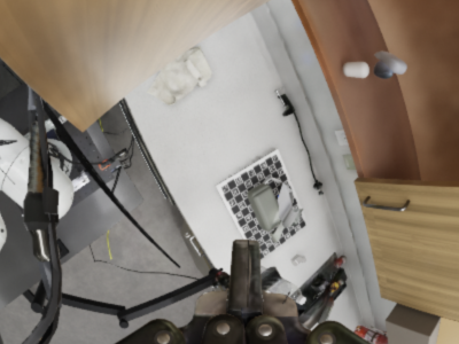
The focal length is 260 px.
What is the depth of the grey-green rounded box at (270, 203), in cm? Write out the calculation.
True size ≈ 19.9 cm
Edges: (255, 186), (291, 225)
Size in the image = √((291 − 255)² + (225 − 186)²) = 53 px
Distance from the camera = focal length × true size / size in the image = 260 × 19.9 / 53 = 97.6 cm
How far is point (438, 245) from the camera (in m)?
0.41
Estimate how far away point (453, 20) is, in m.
0.46
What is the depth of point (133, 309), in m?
0.47
